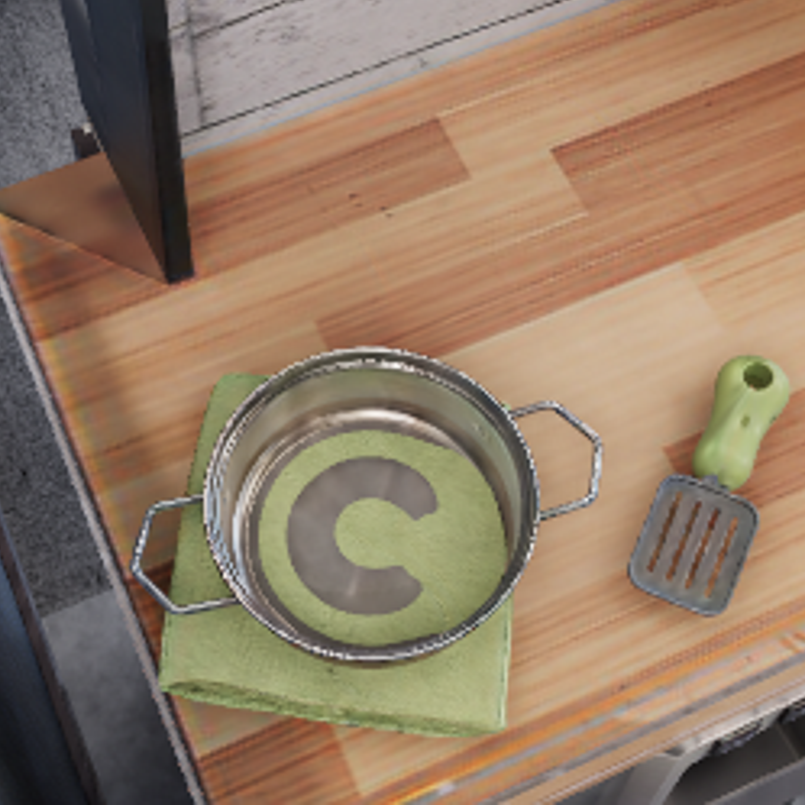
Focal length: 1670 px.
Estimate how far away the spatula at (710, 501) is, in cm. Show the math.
Actual span ≈ 8.7 cm
Edges: (670, 604), (768, 358)
Span in the image = √((768 - 670)² + (604 - 358)²) = 265 px
Distance = focal length · actual span / span in the image = 1670 · 8.7 / 265 = 54.8 cm
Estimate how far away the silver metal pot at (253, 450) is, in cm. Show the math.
Actual span ≈ 10.1 cm
Edges: (243, 400), (490, 616)
Span in the image = √((490 - 243)² + (616 - 400)²) = 328 px
Distance = focal length · actual span / span in the image = 1670 · 10.1 / 328 = 51.4 cm
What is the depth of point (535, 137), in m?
0.608
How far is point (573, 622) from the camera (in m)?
0.517
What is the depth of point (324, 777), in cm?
49.5
